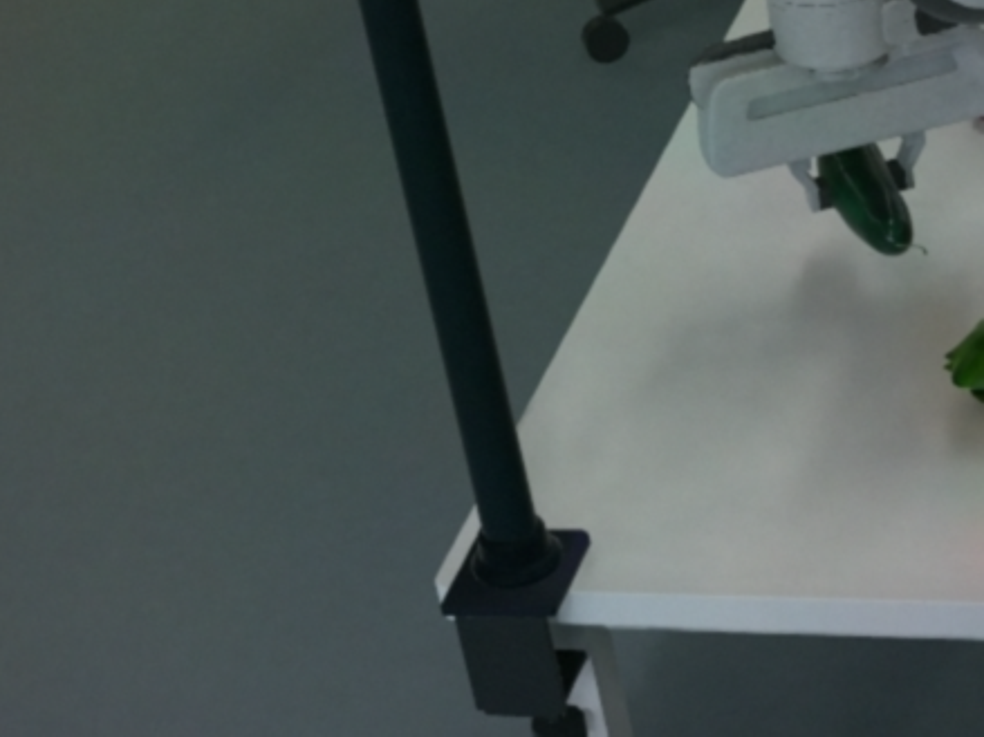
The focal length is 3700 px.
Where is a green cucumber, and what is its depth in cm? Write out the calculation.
Pixel: (852, 180)
Endpoints: (840, 214), (898, 188)
Size in the image = √((898 − 840)² + (214 − 188)²) = 64 px
Actual size ≈ 4.2 cm
Depth = focal length × actual size ÷ size in the image = 3700 × 4.2 ÷ 64 = 242.8 cm
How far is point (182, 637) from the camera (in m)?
3.69
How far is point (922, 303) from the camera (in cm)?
249.4
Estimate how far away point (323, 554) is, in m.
3.77
